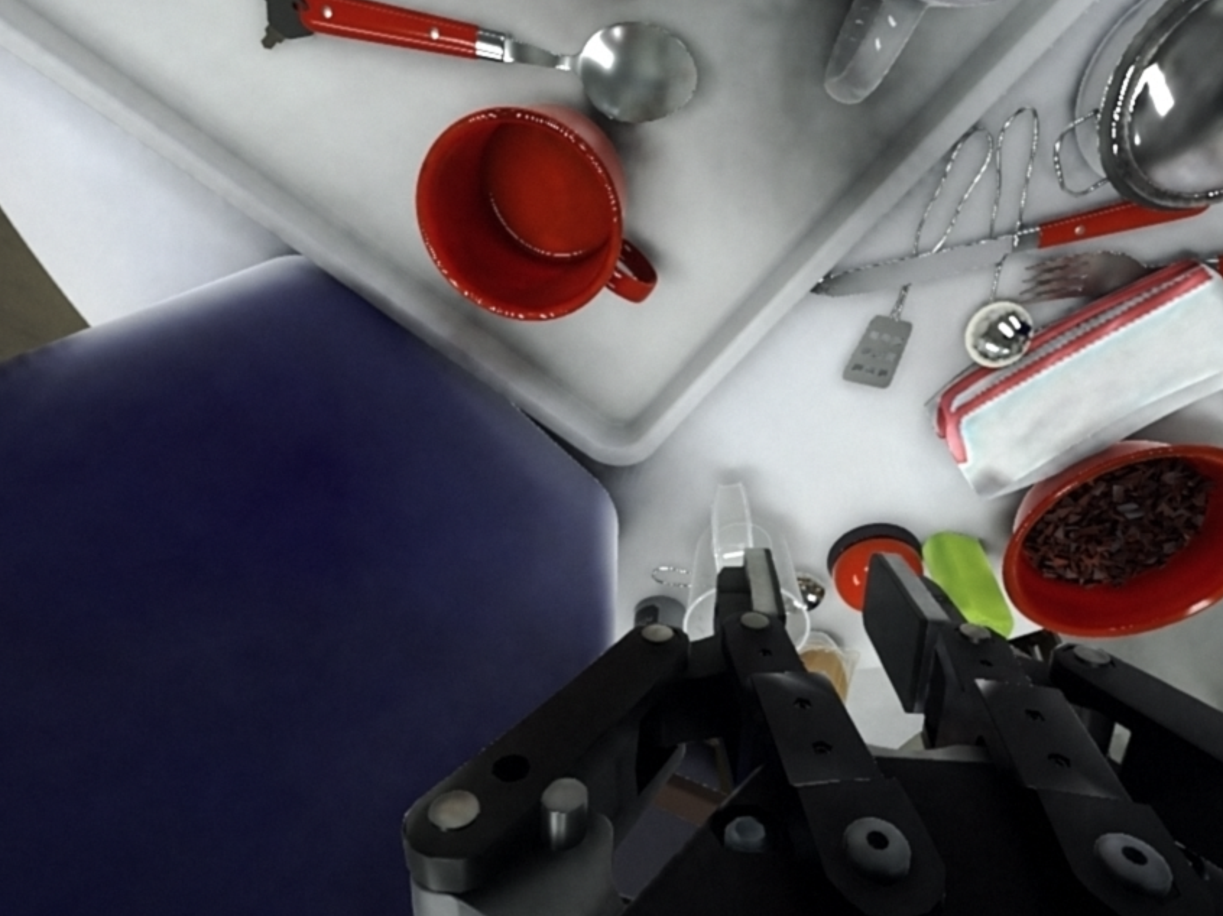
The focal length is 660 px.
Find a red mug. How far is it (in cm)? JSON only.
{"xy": [552, 205], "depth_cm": 36.0}
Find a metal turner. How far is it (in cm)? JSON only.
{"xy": [876, 322], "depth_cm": 39.5}
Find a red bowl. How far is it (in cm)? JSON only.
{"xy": [1181, 529], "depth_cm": 43.6}
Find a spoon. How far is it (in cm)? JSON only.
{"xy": [642, 58], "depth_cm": 31.3}
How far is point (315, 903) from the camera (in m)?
0.184
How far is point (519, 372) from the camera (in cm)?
40.9
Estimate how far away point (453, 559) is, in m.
0.303
